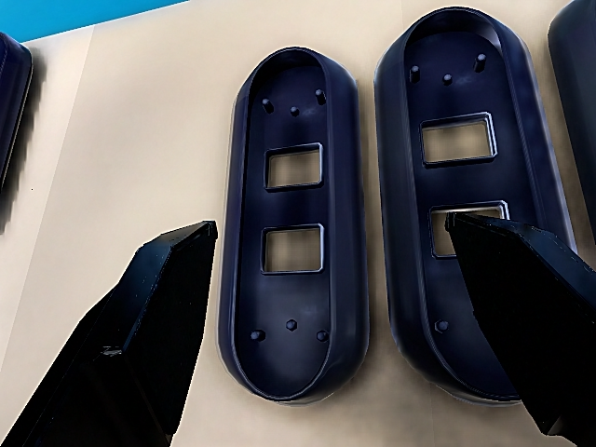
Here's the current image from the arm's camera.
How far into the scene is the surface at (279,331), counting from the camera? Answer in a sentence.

Along the camera's viewing axis, the surface at (279,331) is 14.1 cm out.

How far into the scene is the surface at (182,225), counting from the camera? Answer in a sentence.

Along the camera's viewing axis, the surface at (182,225) is 17.3 cm out.

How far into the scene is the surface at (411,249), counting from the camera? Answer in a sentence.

Along the camera's viewing axis, the surface at (411,249) is 12.3 cm out.

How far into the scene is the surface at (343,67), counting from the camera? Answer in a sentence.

Along the camera's viewing axis, the surface at (343,67) is 16.0 cm out.

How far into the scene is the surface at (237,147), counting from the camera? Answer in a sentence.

Along the camera's viewing axis, the surface at (237,147) is 15.6 cm out.

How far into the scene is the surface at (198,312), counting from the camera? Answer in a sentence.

Along the camera's viewing axis, the surface at (198,312) is 8.4 cm out.

